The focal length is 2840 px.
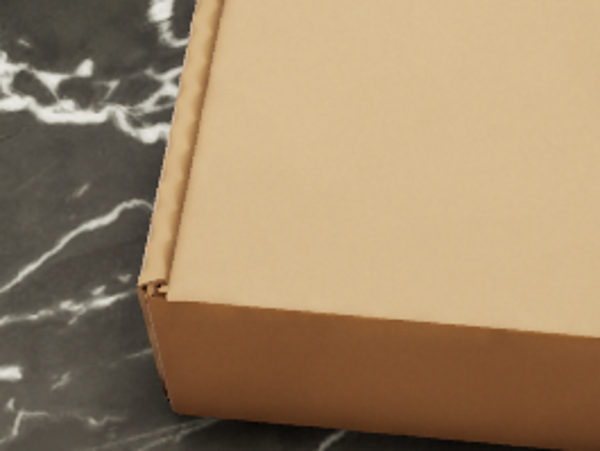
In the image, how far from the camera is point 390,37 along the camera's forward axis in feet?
2.152

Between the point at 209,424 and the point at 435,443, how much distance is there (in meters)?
0.053

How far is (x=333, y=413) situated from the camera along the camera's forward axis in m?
0.657

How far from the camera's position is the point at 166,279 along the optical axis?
62.8cm

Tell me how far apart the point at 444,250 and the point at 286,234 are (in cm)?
3.5

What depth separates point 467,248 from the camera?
2.051ft

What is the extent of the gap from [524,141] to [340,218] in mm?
45

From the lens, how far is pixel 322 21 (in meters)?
0.660

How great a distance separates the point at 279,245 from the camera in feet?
2.065

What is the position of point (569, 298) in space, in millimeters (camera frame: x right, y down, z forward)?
(58, 16, 617)

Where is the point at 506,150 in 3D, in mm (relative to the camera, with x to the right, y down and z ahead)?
(46, -17, 637)

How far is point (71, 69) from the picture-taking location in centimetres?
72.4

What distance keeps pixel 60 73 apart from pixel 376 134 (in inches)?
4.50

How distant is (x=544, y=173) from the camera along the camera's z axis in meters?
0.633
